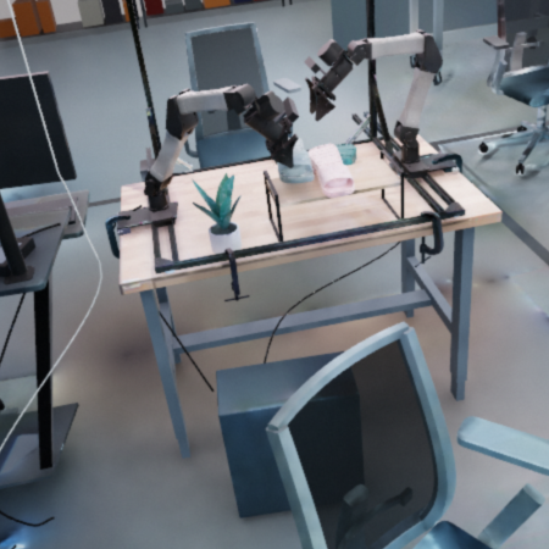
Is the spot at pixel <303, 242> less than 13 ft away from where the picture was taken? (yes/no)
Yes
distance camera the green plant @ <226, 229>
[feet]
7.2 ft
If I'm looking through this camera, how far away is the wooden shelf @ <380, 170> in feet?
7.5 ft
am i right that the office chair @ <360, 405> is further from camera than the pink slipper @ <334, 170>
(yes/no)
No
Tell me the distance from the viewpoint to the spot at pixel <149, 349>. [feet]
10.7 ft
